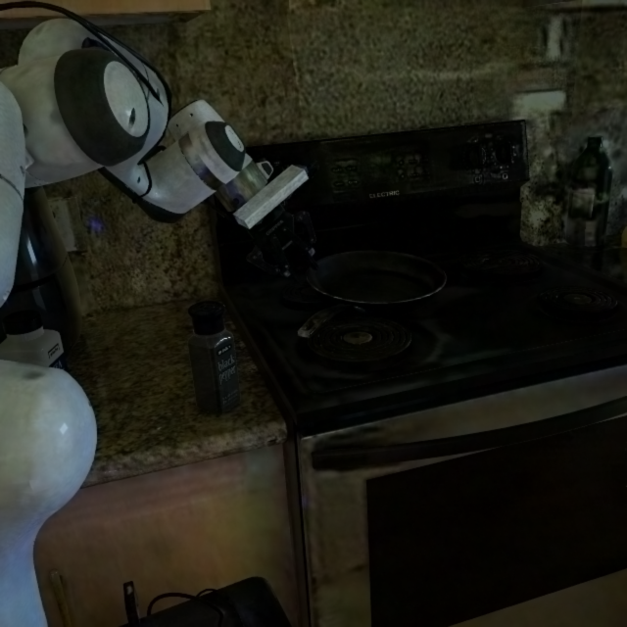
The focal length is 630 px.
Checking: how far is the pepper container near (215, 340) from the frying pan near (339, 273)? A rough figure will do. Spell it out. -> Forty-seven centimetres
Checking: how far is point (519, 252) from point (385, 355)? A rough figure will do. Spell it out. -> Sixty-two centimetres
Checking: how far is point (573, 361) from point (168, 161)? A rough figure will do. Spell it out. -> Seventy-one centimetres
